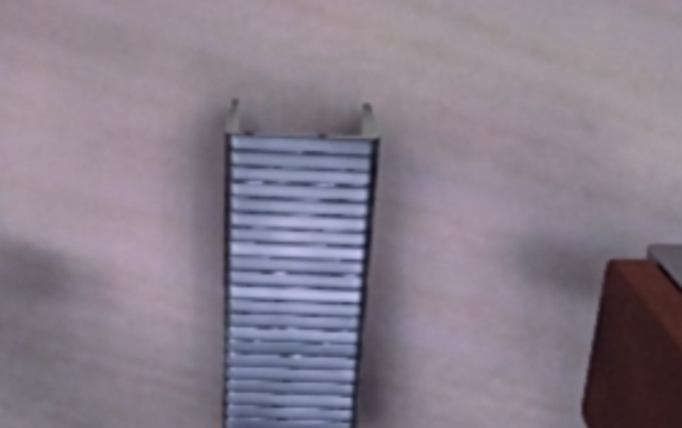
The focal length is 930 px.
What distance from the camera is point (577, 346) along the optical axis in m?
0.089

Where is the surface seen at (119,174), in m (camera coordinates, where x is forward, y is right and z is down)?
(0.081, -0.020, -0.003)

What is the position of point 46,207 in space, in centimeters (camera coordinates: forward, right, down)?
(8.2, -2.6, -0.1)

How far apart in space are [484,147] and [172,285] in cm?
3.1

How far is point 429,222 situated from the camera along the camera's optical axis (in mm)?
84

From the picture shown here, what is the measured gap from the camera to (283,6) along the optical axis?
77 millimetres

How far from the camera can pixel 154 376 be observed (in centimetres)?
8.8

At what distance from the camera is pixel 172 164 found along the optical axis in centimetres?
8.1

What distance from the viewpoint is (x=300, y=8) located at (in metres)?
0.077

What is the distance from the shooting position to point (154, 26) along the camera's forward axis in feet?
0.251

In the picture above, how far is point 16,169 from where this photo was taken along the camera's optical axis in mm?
80

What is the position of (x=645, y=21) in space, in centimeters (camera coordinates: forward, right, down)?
(7.9, 2.4, -1.5)

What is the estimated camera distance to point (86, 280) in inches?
3.33
